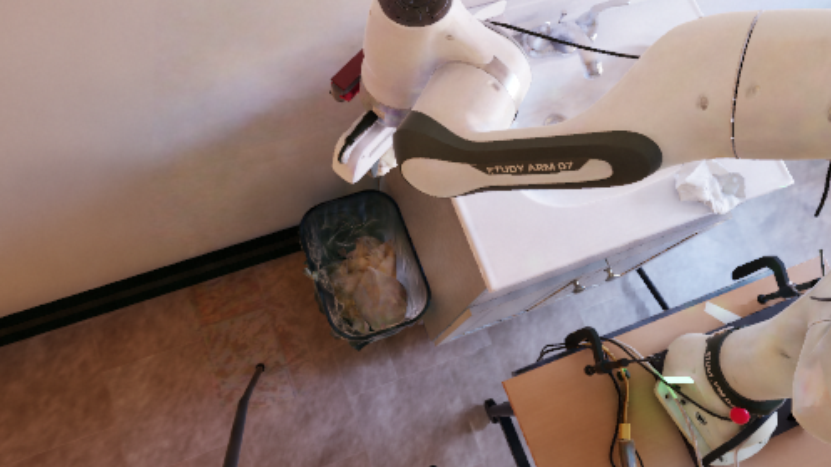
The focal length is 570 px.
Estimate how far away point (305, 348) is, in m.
1.652
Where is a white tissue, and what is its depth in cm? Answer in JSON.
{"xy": [696, 174], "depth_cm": 101.3}
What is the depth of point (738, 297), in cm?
105.9
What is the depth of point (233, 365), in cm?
161.6
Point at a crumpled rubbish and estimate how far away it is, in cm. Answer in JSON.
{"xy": [380, 297], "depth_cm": 153.8}
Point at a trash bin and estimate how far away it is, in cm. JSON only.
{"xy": [350, 213], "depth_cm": 150.4}
